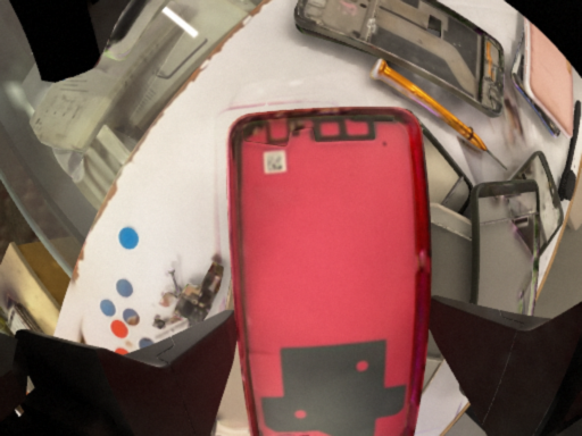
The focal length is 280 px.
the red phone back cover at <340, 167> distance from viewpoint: 10.6 cm
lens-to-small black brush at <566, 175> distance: 17.2 cm
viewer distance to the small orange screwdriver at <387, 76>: 15.1 cm
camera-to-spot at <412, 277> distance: 10.5 cm
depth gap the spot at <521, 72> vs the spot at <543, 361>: 12.3 cm
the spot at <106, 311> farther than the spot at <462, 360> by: 7.3 cm
